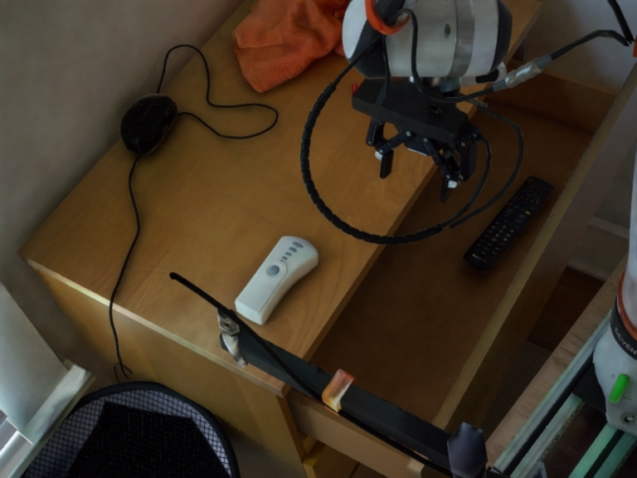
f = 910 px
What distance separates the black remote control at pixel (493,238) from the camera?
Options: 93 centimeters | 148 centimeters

148 centimeters

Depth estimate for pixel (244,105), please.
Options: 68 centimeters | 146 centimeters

146 centimeters

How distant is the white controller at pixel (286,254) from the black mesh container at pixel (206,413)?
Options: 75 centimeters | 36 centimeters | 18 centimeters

36 centimeters

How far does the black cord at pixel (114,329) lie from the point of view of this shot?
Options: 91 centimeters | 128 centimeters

128 centimeters

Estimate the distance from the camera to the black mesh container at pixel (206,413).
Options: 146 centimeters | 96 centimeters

146 centimeters

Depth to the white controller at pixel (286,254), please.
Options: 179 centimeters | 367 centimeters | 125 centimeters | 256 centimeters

125 centimeters

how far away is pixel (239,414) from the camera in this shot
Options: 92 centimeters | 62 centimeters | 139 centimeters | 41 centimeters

139 centimeters

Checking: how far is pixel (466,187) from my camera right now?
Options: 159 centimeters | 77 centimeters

159 centimeters

